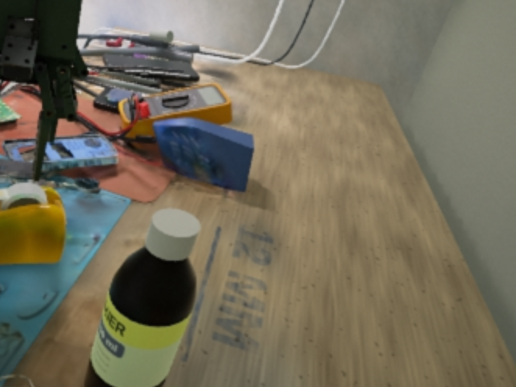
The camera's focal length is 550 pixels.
the blue angular block located at column 189, row 145 length estimate (cm)	12.2
the blue angular block located at column 189, row 145 span across (cm)	7.8
nearest pick (the blue angular block located at column 189, row 145, the yellow tape dispenser located at column 35, row 228)	yellow tape dispenser
the dark bottle observed depth (cm)	32.5
